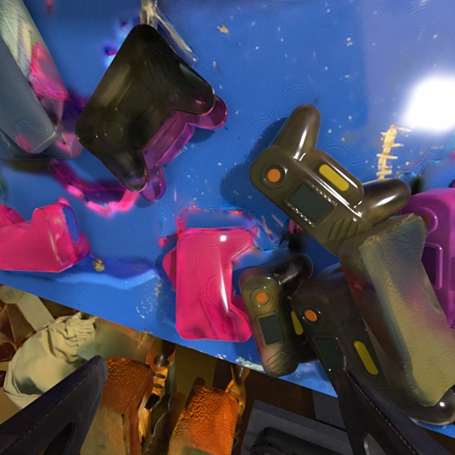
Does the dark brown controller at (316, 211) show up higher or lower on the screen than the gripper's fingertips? Higher
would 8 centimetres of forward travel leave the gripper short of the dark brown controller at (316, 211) Yes
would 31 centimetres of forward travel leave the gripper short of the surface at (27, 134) No
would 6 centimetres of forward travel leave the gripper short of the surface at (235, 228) Yes
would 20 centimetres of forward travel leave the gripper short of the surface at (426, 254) No
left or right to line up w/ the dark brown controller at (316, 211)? Right
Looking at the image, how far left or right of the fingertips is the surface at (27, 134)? Left: 20.7 centimetres
